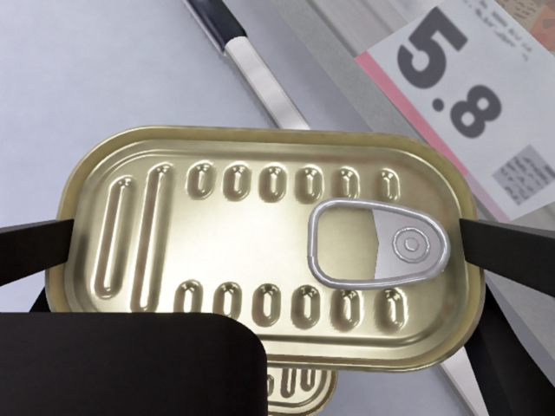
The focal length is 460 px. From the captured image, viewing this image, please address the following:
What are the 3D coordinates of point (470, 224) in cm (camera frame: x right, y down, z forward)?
(4.4, 0.4, 10.4)

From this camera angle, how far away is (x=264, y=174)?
115 millimetres

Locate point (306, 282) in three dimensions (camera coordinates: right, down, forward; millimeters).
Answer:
(7, 17, 105)

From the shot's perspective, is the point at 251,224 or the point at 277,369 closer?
the point at 251,224

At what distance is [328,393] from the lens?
0.690 feet

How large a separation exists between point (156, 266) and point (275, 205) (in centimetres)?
3.2

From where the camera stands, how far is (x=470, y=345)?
0.10m

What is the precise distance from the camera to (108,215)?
111 mm

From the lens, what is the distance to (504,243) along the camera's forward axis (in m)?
0.09

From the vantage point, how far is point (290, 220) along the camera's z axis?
0.11 metres

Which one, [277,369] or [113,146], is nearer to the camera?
[113,146]

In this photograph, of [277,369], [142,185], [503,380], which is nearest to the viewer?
[503,380]

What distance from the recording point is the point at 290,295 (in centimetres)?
10.4

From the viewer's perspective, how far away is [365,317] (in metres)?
0.10

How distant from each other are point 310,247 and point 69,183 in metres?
0.06

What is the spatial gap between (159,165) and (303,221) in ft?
0.13
